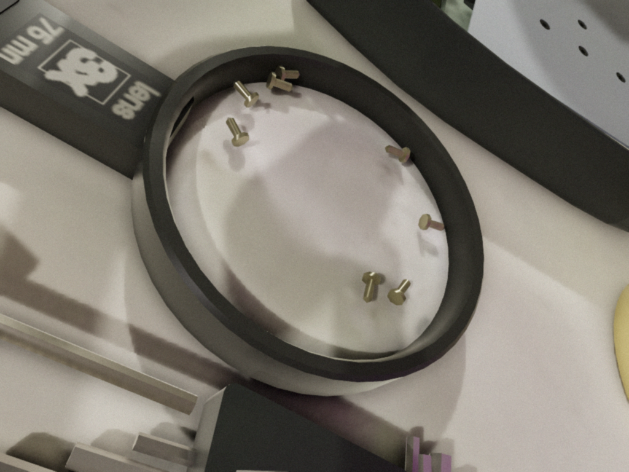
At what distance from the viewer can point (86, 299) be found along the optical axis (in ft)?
0.313

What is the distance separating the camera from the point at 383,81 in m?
0.167

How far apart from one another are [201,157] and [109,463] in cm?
6.2

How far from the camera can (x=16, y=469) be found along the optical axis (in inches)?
2.90

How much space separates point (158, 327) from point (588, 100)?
0.154m

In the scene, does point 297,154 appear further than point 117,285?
Yes

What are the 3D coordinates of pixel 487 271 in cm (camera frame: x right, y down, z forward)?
(5.0, 1.0, 14.9)

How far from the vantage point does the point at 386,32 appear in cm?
15.7

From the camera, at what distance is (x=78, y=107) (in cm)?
9.9

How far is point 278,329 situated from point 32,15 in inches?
3.15

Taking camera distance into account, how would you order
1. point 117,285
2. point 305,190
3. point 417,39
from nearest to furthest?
point 117,285 < point 305,190 < point 417,39

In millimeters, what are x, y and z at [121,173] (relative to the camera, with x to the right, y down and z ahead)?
(-41, -13, 109)

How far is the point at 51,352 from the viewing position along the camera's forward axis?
7.8cm

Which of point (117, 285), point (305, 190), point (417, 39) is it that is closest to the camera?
point (117, 285)

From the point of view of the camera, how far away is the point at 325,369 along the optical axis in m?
0.095

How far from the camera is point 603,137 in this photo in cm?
15.8

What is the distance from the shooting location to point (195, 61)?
0.440 feet

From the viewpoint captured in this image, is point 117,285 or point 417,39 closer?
point 117,285

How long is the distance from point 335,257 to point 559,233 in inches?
3.82

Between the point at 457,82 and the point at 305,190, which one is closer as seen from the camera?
the point at 305,190

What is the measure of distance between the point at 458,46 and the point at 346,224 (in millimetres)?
68

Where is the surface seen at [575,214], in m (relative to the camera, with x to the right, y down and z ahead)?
(0.093, -0.008, 0.184)

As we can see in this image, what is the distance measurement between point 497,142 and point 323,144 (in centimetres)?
7.0
